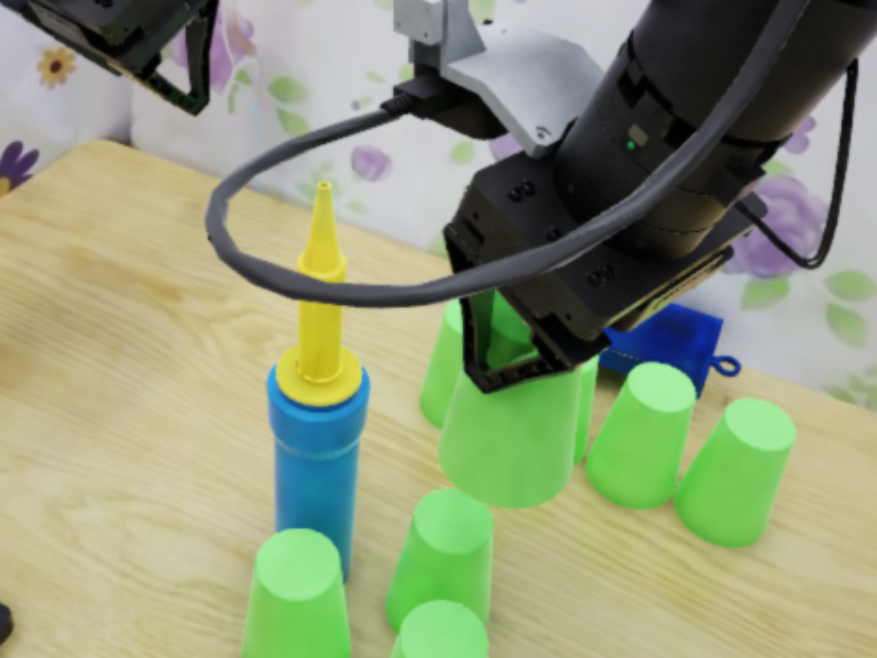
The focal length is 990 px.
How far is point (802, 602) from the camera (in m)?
0.607
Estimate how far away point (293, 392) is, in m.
0.479
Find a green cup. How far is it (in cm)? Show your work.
Position in the image: (525, 463)
Edges: (444, 427), (574, 440)
Apparent span = √((574 - 444)² + (440 - 427)²) = 131 px
Real span ≈ 5.6 cm
Depth = focal length × real span / apparent span = 990 × 5.6 / 131 = 42.3 cm
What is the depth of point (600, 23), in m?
0.677
